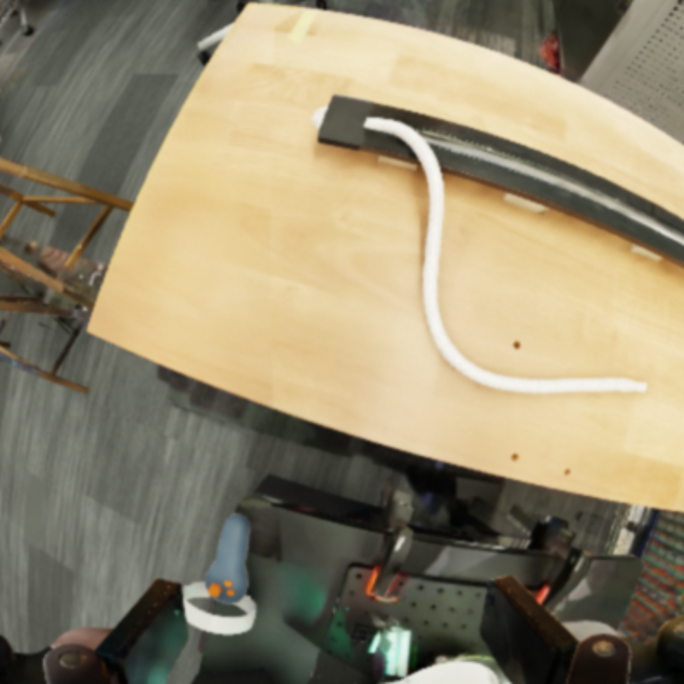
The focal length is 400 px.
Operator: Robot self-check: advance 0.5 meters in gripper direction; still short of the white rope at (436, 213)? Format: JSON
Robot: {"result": false}
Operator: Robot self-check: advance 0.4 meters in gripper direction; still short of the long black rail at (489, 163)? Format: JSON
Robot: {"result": false}
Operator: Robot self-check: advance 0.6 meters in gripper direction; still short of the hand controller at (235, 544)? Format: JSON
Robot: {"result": false}
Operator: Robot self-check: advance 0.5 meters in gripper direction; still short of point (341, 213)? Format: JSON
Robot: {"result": false}
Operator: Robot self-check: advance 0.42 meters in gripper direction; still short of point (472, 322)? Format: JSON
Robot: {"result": false}
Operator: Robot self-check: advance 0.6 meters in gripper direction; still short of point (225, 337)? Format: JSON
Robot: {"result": false}
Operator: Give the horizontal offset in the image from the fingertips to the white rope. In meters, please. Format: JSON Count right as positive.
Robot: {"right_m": 0.118}
